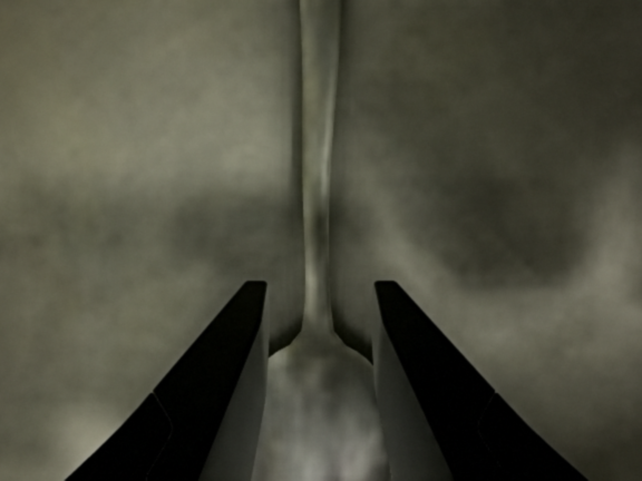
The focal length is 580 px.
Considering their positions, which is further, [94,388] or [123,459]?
[94,388]

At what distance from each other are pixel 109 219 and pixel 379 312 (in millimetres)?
72

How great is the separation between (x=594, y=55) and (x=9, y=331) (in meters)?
0.15

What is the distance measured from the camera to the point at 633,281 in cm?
13.3

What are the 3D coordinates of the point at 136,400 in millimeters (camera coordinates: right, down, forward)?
(-44, 38, 139)

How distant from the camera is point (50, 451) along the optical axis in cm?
14.1

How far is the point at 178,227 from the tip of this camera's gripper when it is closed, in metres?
0.04

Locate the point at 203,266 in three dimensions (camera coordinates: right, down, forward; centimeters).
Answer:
(-2.8, 0.6, 13.5)

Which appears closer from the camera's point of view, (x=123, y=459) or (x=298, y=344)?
(x=123, y=459)

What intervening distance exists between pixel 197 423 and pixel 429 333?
0.04 metres

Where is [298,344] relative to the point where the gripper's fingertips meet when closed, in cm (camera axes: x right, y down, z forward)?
(-0.5, 1.1, 1.9)

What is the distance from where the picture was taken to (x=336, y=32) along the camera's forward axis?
12.7 cm

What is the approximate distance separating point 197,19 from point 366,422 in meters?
0.10

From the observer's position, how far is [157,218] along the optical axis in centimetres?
13.5

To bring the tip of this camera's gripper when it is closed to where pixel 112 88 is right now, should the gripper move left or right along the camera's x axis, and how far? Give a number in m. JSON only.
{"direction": "left", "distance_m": 0.048}

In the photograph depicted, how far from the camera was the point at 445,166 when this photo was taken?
0.13 m

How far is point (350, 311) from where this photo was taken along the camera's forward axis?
13.5 centimetres

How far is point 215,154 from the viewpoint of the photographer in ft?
0.44

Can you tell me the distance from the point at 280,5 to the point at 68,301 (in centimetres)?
8.5

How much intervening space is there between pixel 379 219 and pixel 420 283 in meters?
0.02

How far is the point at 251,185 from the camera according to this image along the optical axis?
0.437ft

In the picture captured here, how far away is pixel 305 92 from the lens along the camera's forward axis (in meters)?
0.13

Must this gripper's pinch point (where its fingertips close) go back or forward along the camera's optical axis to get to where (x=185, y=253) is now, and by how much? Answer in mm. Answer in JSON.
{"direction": "forward", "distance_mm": 24}

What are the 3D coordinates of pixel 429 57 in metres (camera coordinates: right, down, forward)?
(0.024, -0.041, 0.129)

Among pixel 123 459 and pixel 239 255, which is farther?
pixel 239 255
